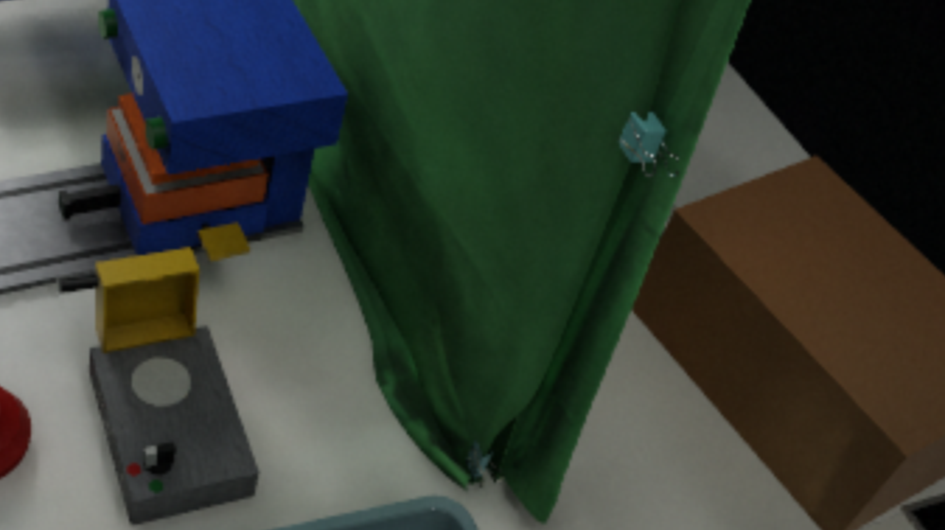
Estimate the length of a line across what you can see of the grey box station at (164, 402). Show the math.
Physical span ≈ 24.2 cm
Endpoints: (122, 258), (197, 510)
Span in pixels = √((197 - 122)² + (510 - 258)²) = 263 px
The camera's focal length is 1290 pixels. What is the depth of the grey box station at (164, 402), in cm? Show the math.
Depth = focal length × physical span / span in pixels = 1290 × 24.2 / 263 = 118.7 cm
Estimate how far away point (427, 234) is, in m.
1.29
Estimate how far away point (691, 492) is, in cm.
129.5
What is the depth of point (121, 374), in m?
1.23
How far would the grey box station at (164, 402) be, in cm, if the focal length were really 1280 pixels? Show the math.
Depth = focal length × physical span / span in pixels = 1280 × 24.2 / 263 = 117.8 cm
